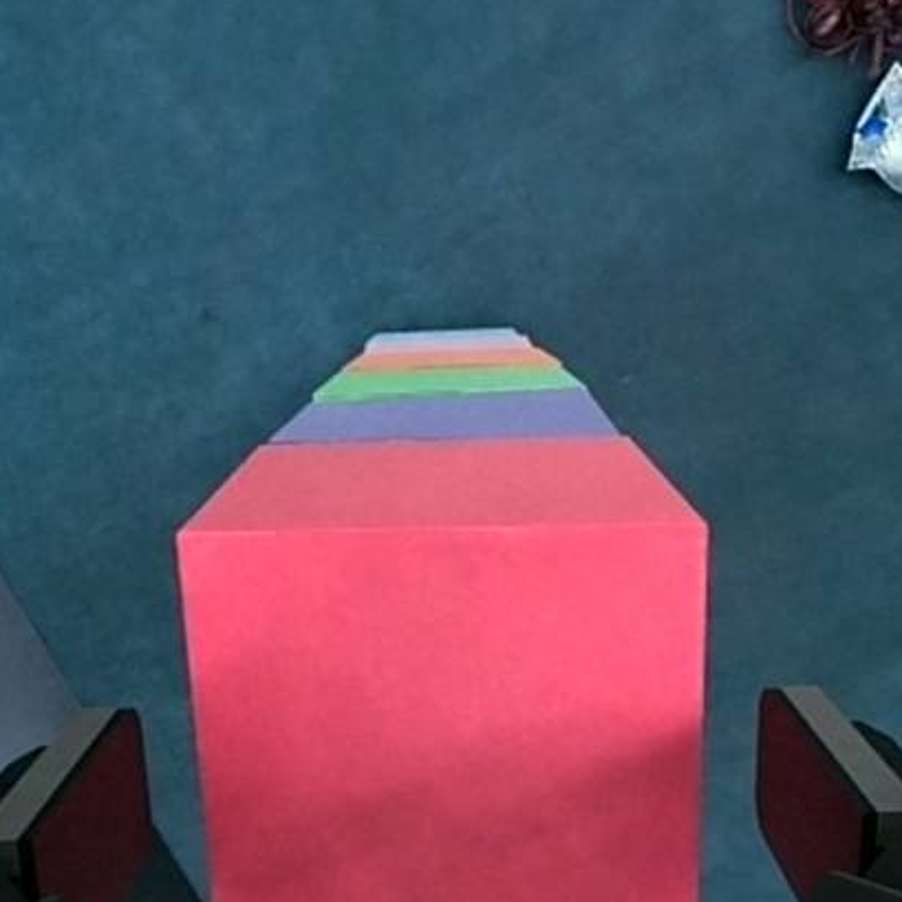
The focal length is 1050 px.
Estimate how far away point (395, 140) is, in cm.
51.3
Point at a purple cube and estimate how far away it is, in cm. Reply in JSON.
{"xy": [351, 417], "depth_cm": 23.8}
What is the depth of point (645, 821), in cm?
14.9
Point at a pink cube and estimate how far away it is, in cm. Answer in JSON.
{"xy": [486, 658], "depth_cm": 14.3}
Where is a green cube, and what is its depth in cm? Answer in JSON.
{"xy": [534, 378], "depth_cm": 29.6}
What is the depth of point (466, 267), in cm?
52.9
